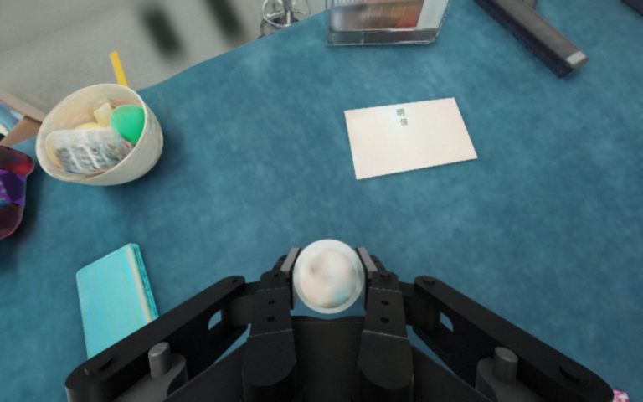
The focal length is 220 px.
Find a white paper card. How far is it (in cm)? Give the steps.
Position in the image: (423, 135)
Opposite edges: (350, 145), (464, 125)
Apparent size = sqrt((464 - 350)**2 + (145 - 125)**2) = 116 px
Real size ~ 14.1 cm
Depth = focal length * real size / apparent size = 220 * 14.1 / 116 = 26.7 cm
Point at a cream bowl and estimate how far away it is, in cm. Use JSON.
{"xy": [84, 100], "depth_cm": 24.9}
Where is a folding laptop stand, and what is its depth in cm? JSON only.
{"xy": [563, 54], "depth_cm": 27.3}
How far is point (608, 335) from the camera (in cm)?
20.7
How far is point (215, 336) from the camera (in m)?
0.10
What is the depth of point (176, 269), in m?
0.24
